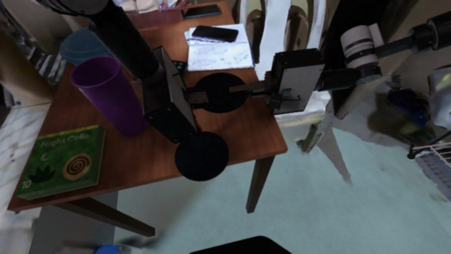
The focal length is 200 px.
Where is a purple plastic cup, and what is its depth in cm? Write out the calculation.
Location: (116, 101)
Edges: (98, 110), (129, 81)
Size in the image = √((129 − 98)² + (110 − 81)²) = 42 px
Real size ≈ 8.5 cm
Depth = focal length × real size ÷ size in the image = 200 × 8.5 ÷ 42 = 40.5 cm
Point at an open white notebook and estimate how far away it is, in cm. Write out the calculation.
Location: (202, 55)
Edges: (189, 50), (250, 45)
Size in the image = √((250 − 189)² + (50 − 45)²) = 61 px
Real size ≈ 20.9 cm
Depth = focal length × real size ÷ size in the image = 200 × 20.9 ÷ 61 = 68.5 cm
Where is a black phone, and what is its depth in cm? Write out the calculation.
Location: (214, 7)
Edges: (185, 14), (218, 8)
Size in the image = √((218 − 185)² + (14 − 8)²) = 34 px
Real size ≈ 14.3 cm
Depth = focal length × real size ÷ size in the image = 200 × 14.3 ÷ 34 = 84.1 cm
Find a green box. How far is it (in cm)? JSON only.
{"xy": [79, 165], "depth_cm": 40.8}
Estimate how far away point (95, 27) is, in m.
0.210
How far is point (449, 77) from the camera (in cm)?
89.8
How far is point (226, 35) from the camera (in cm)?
69.4
